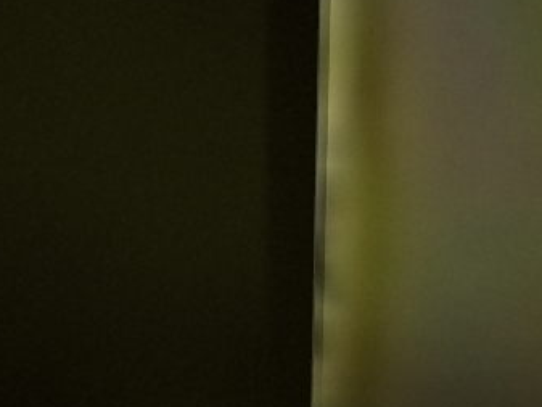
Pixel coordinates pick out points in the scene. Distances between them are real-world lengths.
distance the point at (489, 250) to the point at (457, 205):
4 mm
real distance the point at (351, 110) to the point at (7, 356):
32 mm
the point at (288, 63) z distance from camera:
50 mm
the point at (489, 250) camera distance:
50 mm
